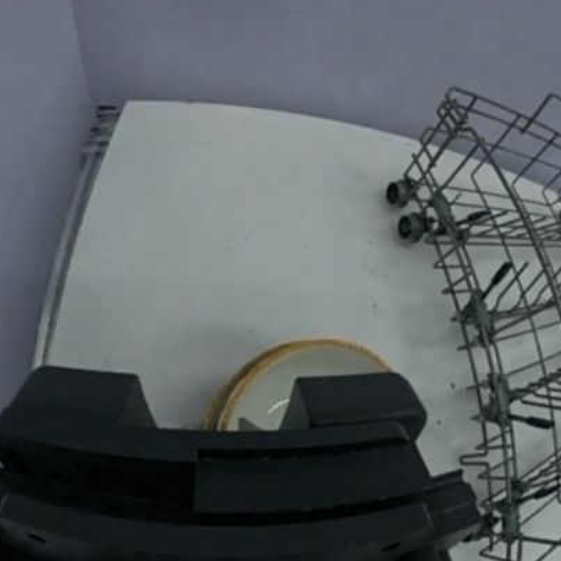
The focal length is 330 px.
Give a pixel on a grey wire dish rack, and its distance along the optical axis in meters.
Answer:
[416, 230], 0.347 meters

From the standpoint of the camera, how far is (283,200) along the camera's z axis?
0.358 metres

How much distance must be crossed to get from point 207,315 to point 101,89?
0.354 m

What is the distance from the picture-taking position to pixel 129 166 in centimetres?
33.4

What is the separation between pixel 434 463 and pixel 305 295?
0.217m

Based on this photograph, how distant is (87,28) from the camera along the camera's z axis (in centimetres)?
27.1

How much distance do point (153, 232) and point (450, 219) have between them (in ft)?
0.958

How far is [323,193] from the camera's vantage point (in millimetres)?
375

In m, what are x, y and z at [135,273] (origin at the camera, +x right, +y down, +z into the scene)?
(-0.134, -0.006, 0.286)

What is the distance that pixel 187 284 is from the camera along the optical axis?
0.294m

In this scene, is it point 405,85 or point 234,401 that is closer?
point 234,401

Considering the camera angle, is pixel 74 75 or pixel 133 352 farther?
pixel 74 75

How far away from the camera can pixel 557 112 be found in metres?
0.405

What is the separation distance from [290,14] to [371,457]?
1.391 feet

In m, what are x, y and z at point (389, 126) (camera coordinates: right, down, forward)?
(0.181, -0.241, 0.475)

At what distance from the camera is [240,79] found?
38.6 cm

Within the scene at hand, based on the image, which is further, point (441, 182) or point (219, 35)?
point (441, 182)

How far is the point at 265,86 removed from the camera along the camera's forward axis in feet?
1.313
